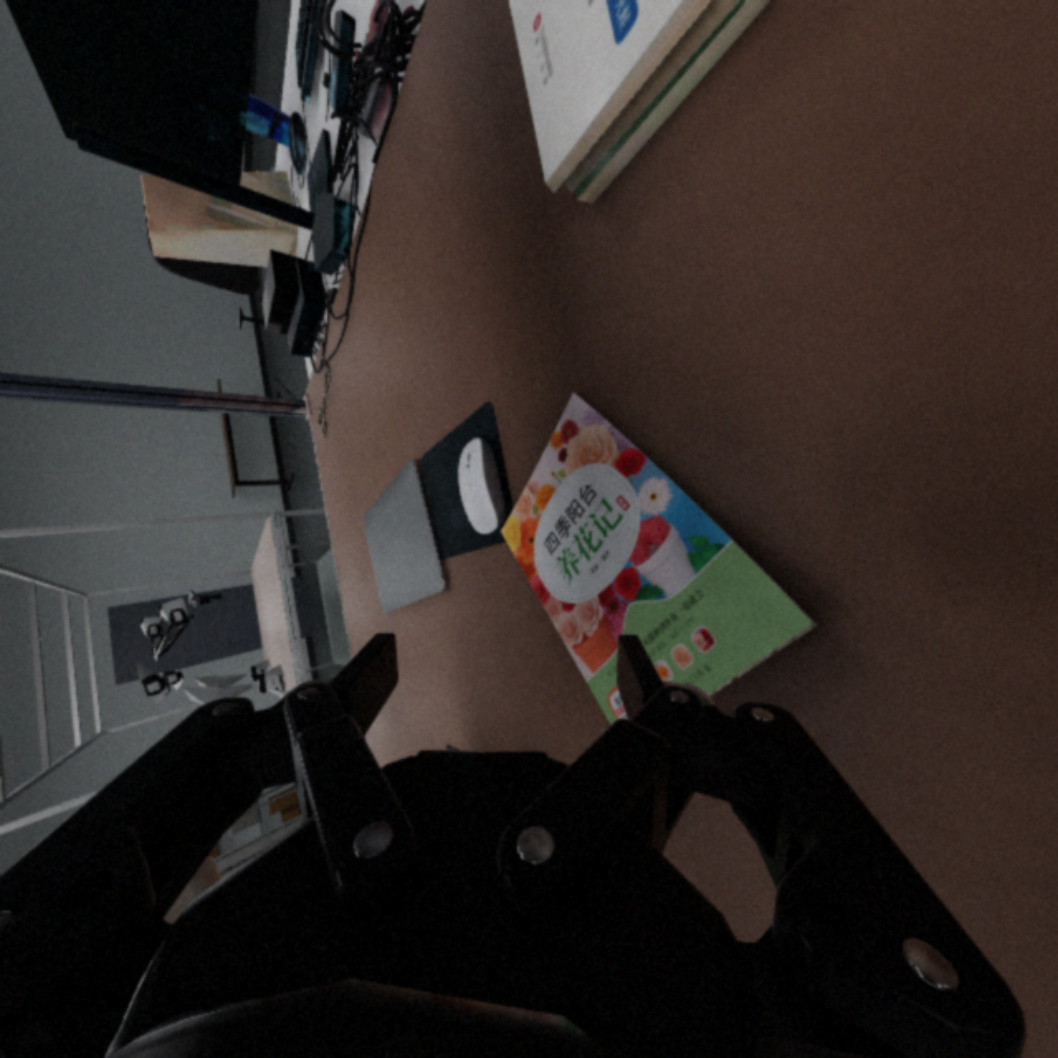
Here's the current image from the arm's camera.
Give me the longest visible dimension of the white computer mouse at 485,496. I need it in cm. Looks like 11.0 centimetres.
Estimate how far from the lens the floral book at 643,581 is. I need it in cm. Depth: 28.6 centimetres.
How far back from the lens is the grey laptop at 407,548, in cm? Looks like 64.2 centimetres.
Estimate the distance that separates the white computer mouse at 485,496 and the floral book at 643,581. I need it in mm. Roughly 207 millimetres in a straight line.
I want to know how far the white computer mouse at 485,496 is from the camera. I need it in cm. Somewhere near 42.4 centimetres.
